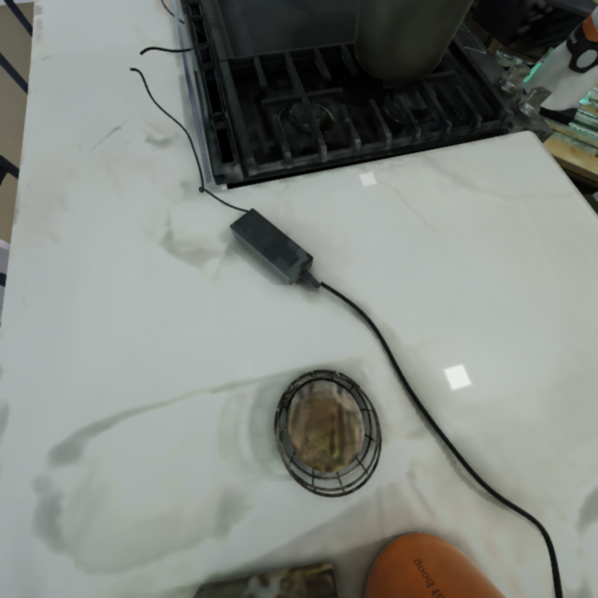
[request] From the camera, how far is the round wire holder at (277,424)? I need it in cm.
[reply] 24.7 centimeters
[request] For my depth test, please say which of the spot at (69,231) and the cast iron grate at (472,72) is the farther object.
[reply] The cast iron grate at (472,72)
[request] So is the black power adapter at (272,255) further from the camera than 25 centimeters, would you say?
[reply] Yes
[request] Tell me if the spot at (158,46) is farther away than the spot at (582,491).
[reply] Yes
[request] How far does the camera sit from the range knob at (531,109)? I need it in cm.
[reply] 48.0 centimeters
